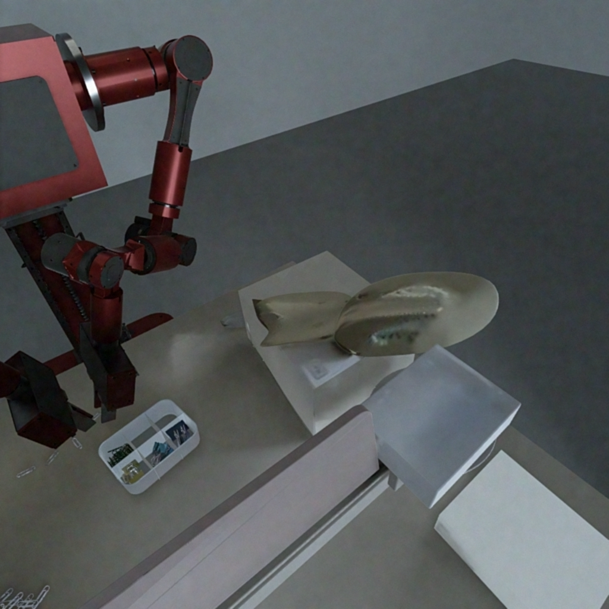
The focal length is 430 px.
Work out how far the pale box near 430,411 is from the pinkish divider near 204,583. Use centimeters. Use a full sentence.
Answer:
The Euclidean distance from the pale box near 430,411 to the pinkish divider near 204,583 measures 33.5 cm.
Point 478,543 is further than the pinkish divider near 204,583 by how much? Use centimeters. Use a full sentence.
Answer:
Behind the pinkish divider near 204,583, at a greater camera distance, sits point 478,543, by 17.0 cm.
For this image, determine the depth of the pale box near 430,411. Use centimeters. Use a full sentence.
Answer:
Along the camera's viewing axis, the pale box near 430,411 is 57.8 cm out.
Estimate the distance from the camera to point 71,308. Use centimeters. Use a full sentence.
Answer:
In camera coordinates, point 71,308 has a depth of 131.6 cm.
Find the distance between point 236,496 and the camera. Use centimeters. Use a full sentence.
Answer:
Seen from the camera, point 236,496 lies at a depth of 40.0 cm.
How far is point 118,449 from where the picture was taken? Use centimeters. Use a full sentence.
Answer:
Looking through the camera, point 118,449 is about 78.9 cm away.
distance from camera to point 109,367? Use centimeters. Use a full sentence.
Answer:
The camera is separated from point 109,367 by 68.2 cm.
